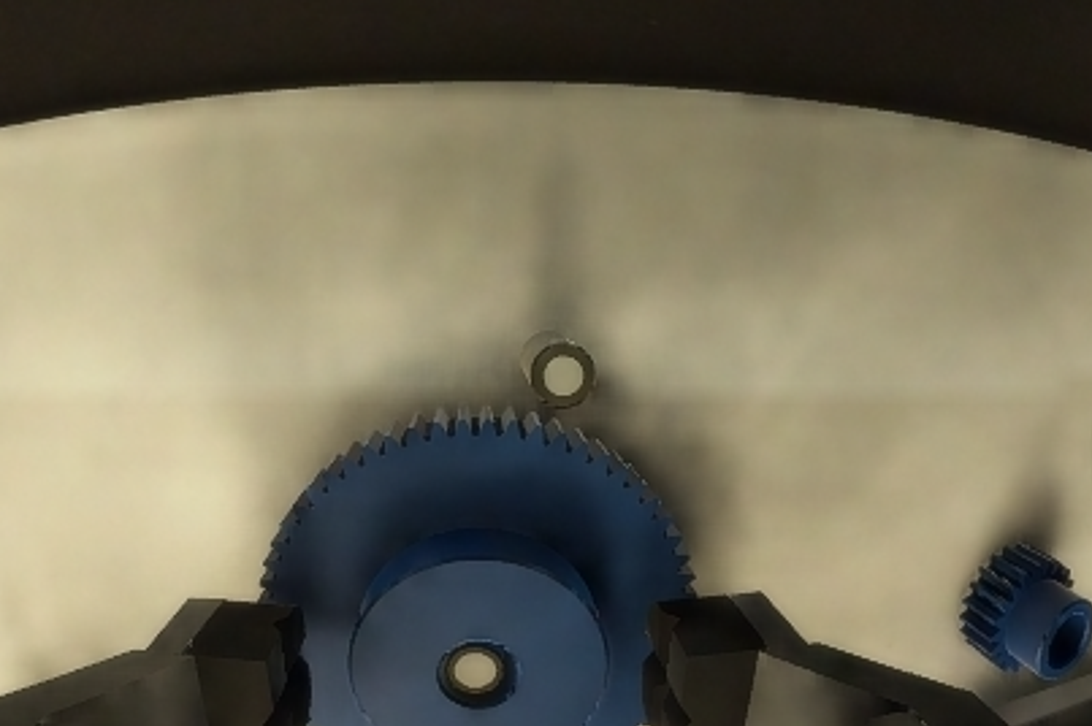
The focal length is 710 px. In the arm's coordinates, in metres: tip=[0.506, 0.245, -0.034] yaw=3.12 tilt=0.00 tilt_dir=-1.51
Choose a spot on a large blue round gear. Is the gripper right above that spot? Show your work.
Large blue round gear: at (499, 510)
Going straight down, the gripper lands at: (475, 600)
Error right in the image: about 0.003 m
Error up in the image: about 0.018 m
Image right, in the arm's axes = (cos(yaw), sin(yaw)) = (cos(3.12), sin(3.12)) = (-1.000, 0.022)
Image up, in the arm's axes = (-sin(yaw), cos(yaw)) = (-0.022, -1.000)
Move = error right * image right + error up * image up = 0.003 * (-1.000, 0.022) + 0.018 * (-0.022, -1.000) = (-0.003, -0.018) m
Target = tip + move = (0.506, 0.245) + (-0.003, -0.018) = (0.503, 0.227) m
Distance to move = sqrt((-0.003)^2 + (-0.018)^2) = 0.018 m
Lined up (within 0.02 m)? 0.018 < 0.02, so yes
